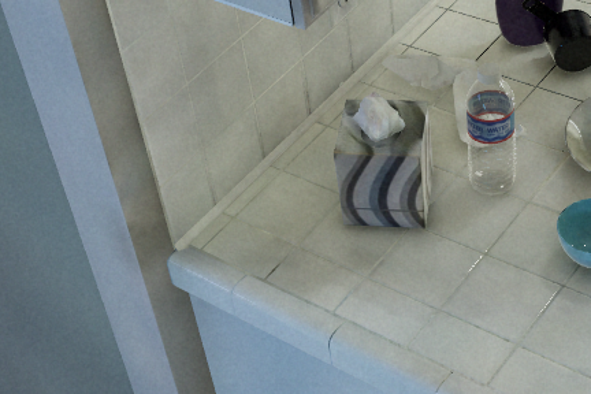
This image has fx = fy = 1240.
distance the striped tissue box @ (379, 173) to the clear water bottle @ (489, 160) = 0.15 m
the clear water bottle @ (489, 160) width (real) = 0.06 m
